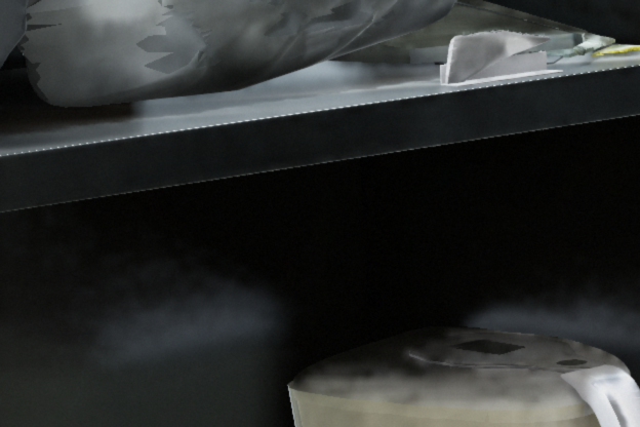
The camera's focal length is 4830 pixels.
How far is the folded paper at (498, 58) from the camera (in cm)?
250.8
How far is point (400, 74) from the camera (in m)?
2.605
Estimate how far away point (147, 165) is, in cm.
236.2
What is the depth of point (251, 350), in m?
2.850
